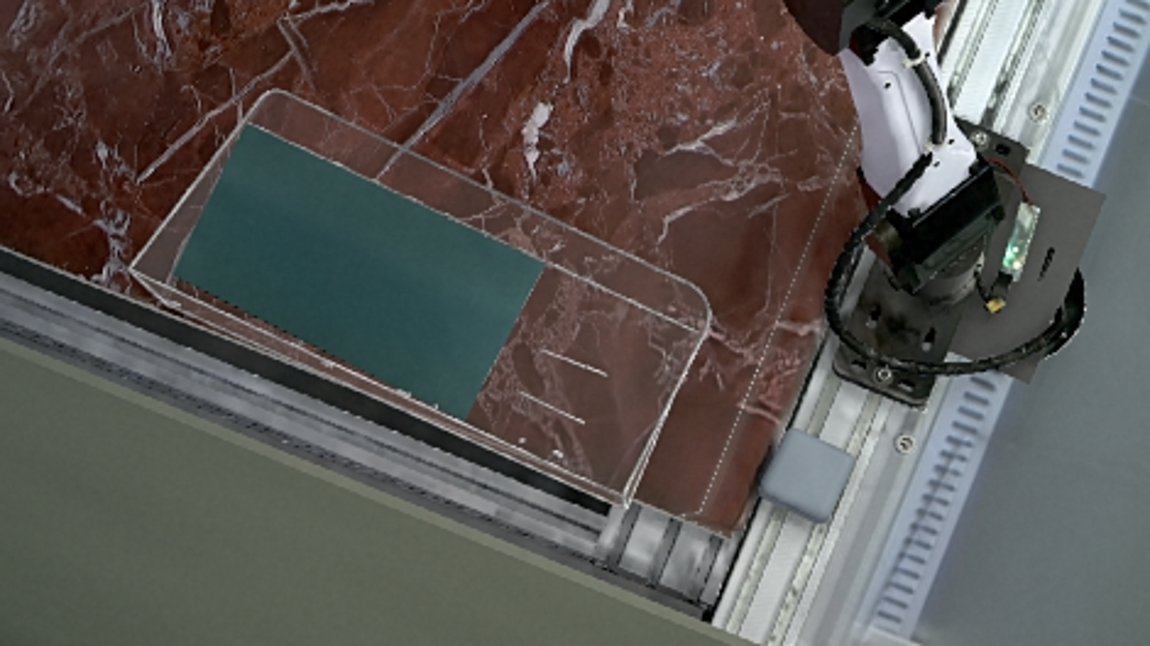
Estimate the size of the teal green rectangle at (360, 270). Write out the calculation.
True size ~ 20.5 cm
Edge pixels: (210, 195), (503, 342)
Size in pixels = sqrt((503 - 210)**2 + (342 - 195)**2) = 328 px
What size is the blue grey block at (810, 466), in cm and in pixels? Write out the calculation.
True size ~ 5.3 cm
Edge pixels: (790, 510), (823, 440)
Size in pixels = sqrt((823 - 790)**2 + (510 - 440)**2) = 77 px
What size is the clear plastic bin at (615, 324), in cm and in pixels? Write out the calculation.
True size ~ 32.9 cm
Edge pixels: (192, 183), (672, 399)
Size in pixels = sqrt((672 - 192)**2 + (399 - 183)**2) = 526 px
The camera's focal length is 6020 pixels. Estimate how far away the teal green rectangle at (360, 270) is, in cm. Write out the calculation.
Distance = focal length * true size / size in pixels = 6020 * 20.5 / 328 = 376.2 cm
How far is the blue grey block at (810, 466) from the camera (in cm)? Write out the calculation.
Distance = focal length * true size / size in pixels = 6020 * 5.3 / 77 = 414.4 cm
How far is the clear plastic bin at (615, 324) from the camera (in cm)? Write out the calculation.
Distance = focal length * true size / size in pixels = 6020 * 32.9 / 526 = 376.5 cm
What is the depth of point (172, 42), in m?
4.149
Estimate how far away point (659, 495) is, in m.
4.087
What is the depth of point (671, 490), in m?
4.089
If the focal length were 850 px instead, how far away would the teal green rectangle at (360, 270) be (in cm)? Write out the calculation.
Distance = focal length * true size / size in pixels = 850 * 20.5 / 328 = 53.1 cm
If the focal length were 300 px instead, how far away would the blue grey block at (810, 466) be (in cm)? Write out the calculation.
Distance = focal length * true size / size in pixels = 300 * 5.3 / 77 = 20.6 cm
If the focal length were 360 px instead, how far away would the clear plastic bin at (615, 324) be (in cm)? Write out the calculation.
Distance = focal length * true size / size in pixels = 360 * 32.9 / 526 = 22.5 cm
